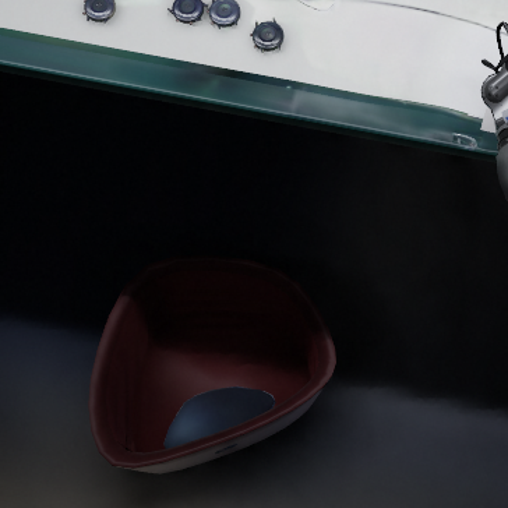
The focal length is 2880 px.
How far is the red basin from where the picture was taken? Round it.
Answer: From the lens, the red basin is about 5.2 m away.
Tell me the width of the red basin in the real world. Round it.
Answer: The width across the red basin works out to 0.4 m.
